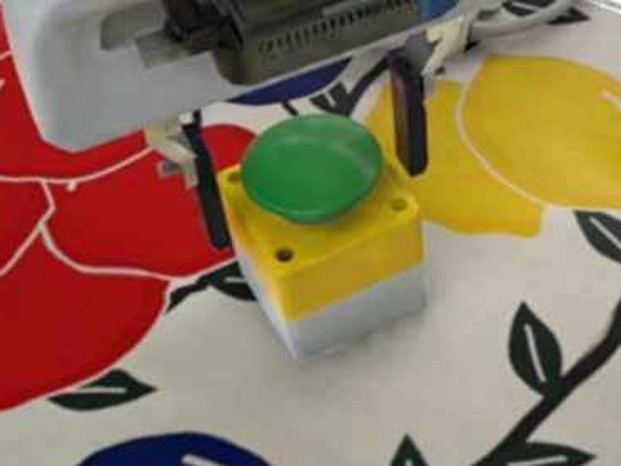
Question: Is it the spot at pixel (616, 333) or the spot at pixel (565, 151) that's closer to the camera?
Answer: Going with the spot at pixel (616, 333).

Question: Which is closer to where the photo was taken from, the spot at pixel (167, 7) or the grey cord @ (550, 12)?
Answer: The spot at pixel (167, 7), by the look of it.

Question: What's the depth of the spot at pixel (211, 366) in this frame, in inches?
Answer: Close to 21.1 inches.

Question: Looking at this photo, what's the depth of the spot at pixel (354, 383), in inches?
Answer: Around 20.5 inches.

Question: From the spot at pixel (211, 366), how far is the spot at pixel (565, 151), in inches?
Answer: Approximately 8.4 inches.

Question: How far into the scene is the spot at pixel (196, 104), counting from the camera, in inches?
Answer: The spot at pixel (196, 104) sits about 16.8 inches away.

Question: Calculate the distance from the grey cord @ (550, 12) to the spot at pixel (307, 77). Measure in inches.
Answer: I'd say 5.6 inches.

